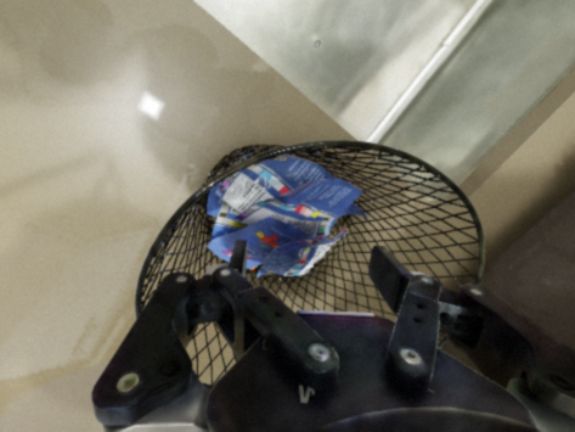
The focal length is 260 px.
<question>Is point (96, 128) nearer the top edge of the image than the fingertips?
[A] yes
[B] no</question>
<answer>A</answer>
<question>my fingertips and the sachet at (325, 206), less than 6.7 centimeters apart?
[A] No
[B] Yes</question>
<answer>B</answer>
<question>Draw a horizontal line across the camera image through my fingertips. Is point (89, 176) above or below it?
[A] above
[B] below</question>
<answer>A</answer>
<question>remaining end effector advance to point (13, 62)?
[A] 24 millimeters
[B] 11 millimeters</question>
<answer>A</answer>
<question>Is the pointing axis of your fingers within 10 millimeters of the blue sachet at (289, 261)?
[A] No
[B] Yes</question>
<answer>A</answer>
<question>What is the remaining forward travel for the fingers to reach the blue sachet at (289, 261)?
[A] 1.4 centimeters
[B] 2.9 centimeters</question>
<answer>B</answer>
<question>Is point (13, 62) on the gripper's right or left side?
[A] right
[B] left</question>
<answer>B</answer>
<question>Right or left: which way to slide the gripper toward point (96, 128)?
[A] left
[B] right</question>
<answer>A</answer>
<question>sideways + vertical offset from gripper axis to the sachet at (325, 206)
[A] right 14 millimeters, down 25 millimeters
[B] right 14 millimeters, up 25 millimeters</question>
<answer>B</answer>
